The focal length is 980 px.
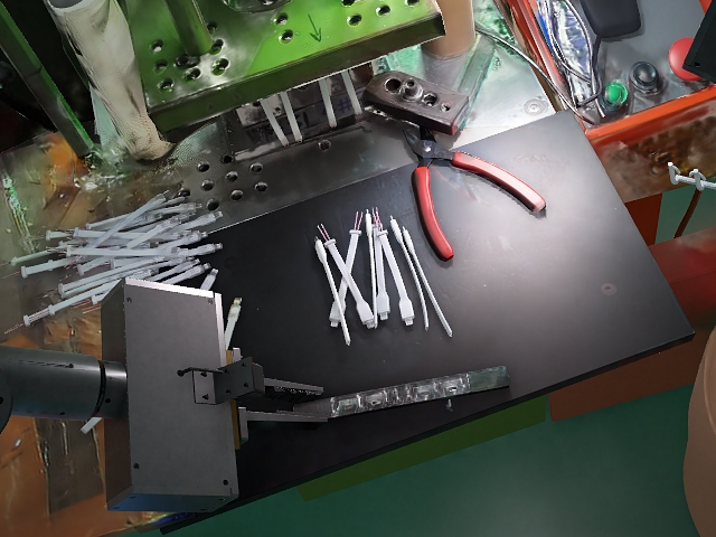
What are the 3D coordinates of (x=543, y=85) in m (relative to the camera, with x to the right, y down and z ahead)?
(0.194, -0.192, 1.032)

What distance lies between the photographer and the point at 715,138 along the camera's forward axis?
1027 mm

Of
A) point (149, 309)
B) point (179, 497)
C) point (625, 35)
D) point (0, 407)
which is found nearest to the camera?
point (0, 407)

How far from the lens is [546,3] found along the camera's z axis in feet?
3.303

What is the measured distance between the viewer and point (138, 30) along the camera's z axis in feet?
2.907

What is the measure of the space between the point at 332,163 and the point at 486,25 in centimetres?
22.6

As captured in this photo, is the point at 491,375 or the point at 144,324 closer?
the point at 144,324

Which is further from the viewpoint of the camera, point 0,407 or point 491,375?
point 491,375

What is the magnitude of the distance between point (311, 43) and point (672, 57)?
38.5cm

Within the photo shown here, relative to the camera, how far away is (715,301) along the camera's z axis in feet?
4.603

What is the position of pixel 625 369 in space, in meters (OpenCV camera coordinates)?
(0.416, 0.157, 1.529)

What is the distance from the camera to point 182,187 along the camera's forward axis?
0.981 m

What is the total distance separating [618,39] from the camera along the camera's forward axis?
1.021 metres

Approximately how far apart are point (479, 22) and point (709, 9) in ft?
1.182

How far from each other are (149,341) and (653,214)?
0.805 metres

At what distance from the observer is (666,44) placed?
1.017 meters

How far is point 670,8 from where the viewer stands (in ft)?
3.355
